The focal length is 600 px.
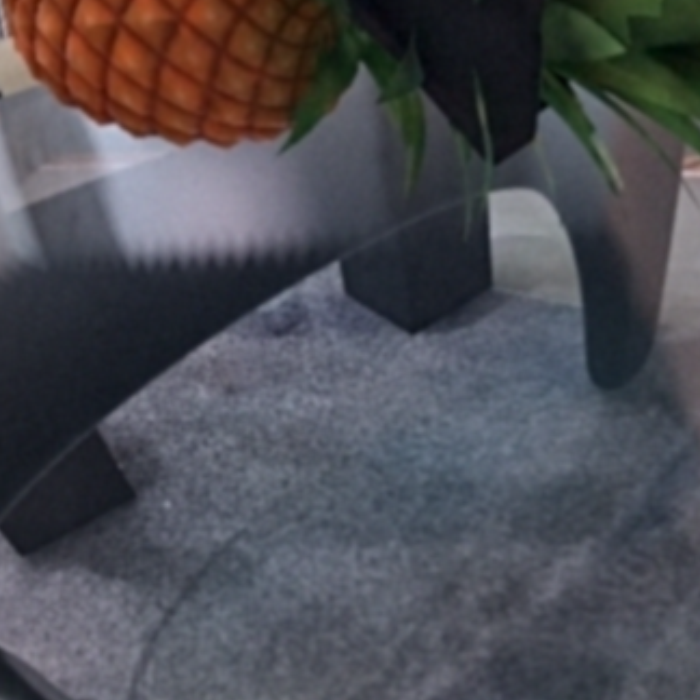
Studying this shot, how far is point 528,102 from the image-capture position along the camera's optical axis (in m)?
0.104

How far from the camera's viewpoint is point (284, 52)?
126 millimetres

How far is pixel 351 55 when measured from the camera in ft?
0.416

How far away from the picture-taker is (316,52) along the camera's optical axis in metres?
0.134

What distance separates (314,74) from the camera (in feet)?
0.436

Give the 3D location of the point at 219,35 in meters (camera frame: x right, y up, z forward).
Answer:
(-0.031, 0.067, 0.117)

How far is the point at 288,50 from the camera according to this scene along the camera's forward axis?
4.97 inches

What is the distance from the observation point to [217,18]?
0.114 m

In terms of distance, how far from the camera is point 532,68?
99 mm

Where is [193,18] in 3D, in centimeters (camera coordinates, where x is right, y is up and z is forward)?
(-3.7, 6.9, 11.4)

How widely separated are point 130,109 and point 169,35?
1.21 inches

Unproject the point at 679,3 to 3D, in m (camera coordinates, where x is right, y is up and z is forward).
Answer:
(0.056, 0.058, 0.079)

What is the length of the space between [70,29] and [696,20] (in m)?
0.142

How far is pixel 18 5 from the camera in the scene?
5.22 inches

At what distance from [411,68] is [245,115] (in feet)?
0.186
